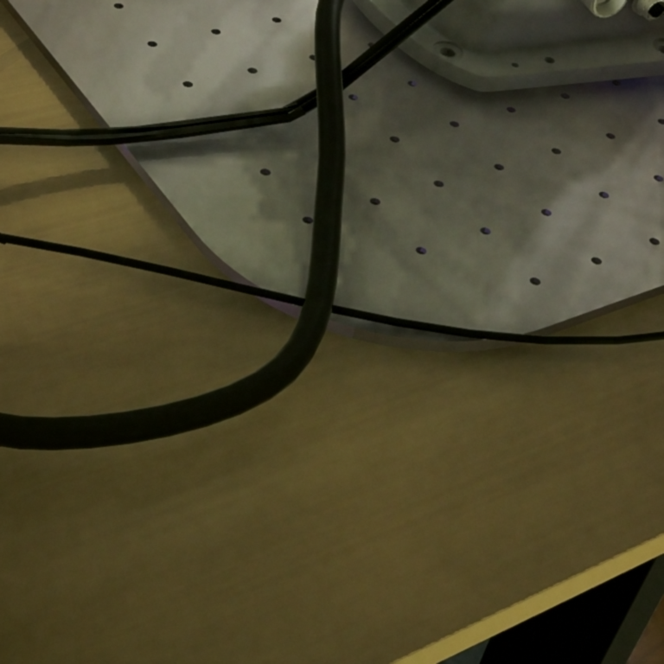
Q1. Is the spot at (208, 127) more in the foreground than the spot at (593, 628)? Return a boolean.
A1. true

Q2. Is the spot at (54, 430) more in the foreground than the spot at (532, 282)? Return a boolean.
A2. true

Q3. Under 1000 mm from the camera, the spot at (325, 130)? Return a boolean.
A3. true

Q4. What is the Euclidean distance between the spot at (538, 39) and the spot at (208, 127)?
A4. The spot at (538, 39) and the spot at (208, 127) sit about 202 mm from each other.

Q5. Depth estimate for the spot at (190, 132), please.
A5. As far as I can tell, the spot at (190, 132) is 687 mm from the camera.

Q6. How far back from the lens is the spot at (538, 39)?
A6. The spot at (538, 39) has a depth from the camera of 780 mm.

